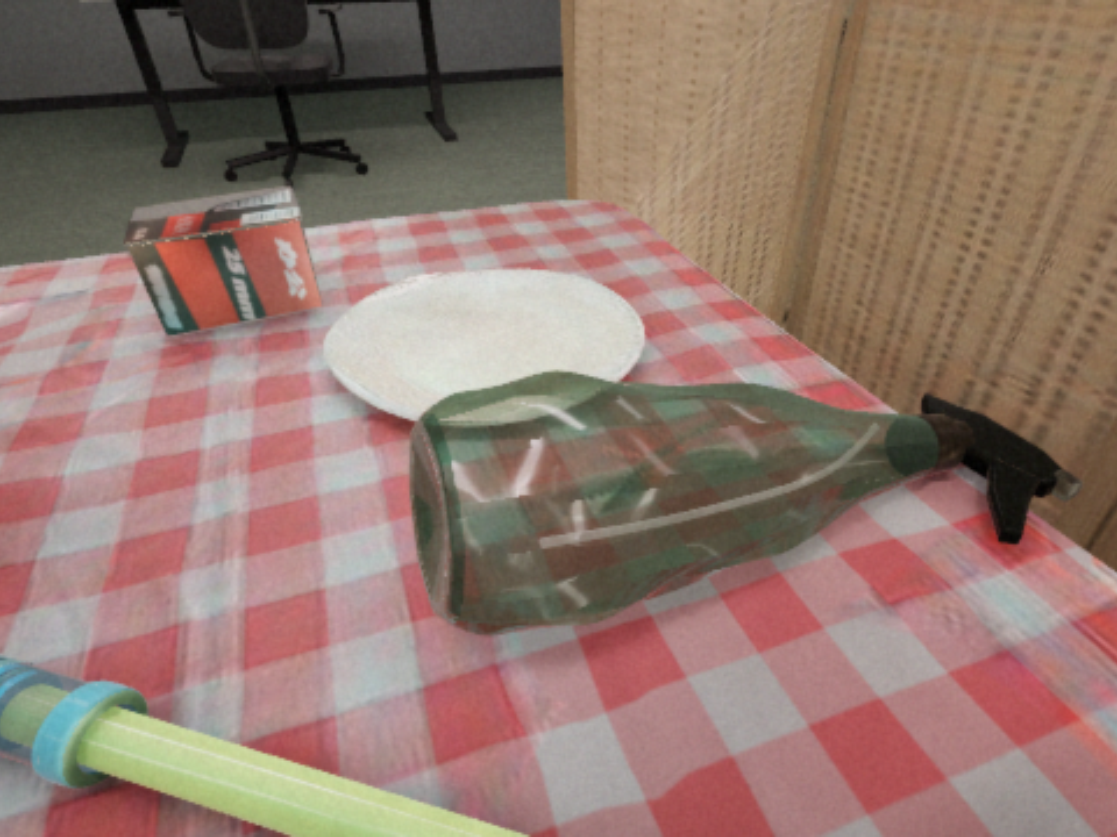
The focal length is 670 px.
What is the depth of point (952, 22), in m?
0.610
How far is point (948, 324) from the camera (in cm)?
65.7
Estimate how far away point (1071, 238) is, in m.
0.516
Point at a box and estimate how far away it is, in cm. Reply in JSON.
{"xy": [240, 284], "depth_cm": 45.7}
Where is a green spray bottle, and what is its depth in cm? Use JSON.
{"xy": [617, 484], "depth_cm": 21.7}
